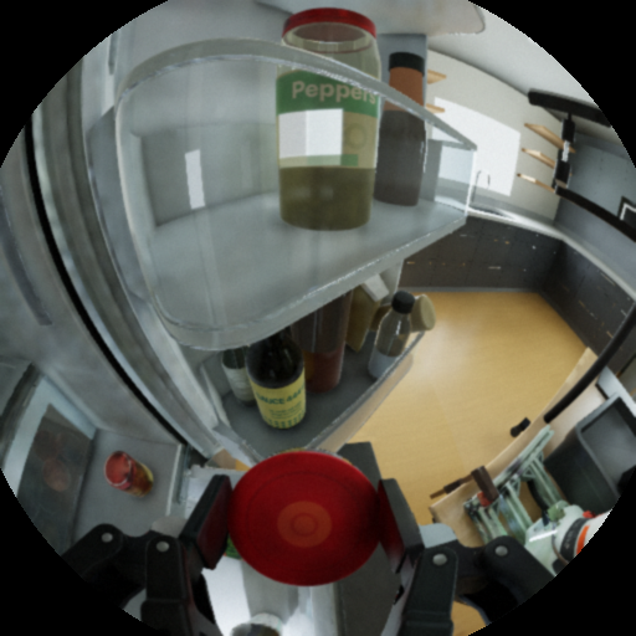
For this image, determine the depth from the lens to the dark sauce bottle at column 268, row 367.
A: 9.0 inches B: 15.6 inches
A
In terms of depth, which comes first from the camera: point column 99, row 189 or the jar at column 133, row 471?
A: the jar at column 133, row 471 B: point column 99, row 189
B
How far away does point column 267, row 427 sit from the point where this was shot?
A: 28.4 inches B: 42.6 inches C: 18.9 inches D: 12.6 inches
D
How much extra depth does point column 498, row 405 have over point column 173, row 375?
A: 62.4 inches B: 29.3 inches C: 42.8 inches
C
